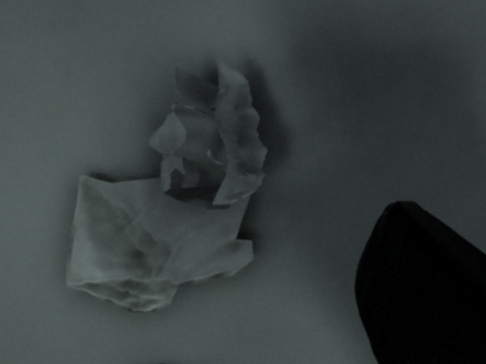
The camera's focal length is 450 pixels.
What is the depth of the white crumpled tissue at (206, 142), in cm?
14.9
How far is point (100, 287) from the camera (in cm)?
18.0
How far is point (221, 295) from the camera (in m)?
0.19
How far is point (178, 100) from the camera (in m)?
0.14
